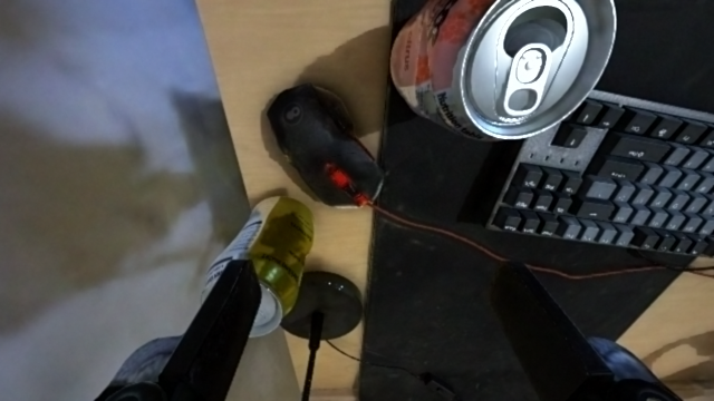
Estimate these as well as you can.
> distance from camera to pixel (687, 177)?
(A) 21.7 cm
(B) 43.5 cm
(A) 21.7 cm
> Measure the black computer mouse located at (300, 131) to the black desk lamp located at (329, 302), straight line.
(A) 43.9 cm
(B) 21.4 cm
(B) 21.4 cm
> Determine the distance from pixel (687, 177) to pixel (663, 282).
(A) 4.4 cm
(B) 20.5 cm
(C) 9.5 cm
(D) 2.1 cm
(B) 20.5 cm
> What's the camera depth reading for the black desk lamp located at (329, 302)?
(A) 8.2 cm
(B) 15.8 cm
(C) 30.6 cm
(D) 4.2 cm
(C) 30.6 cm
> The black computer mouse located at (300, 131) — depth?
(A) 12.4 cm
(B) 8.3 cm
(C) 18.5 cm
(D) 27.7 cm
(C) 18.5 cm
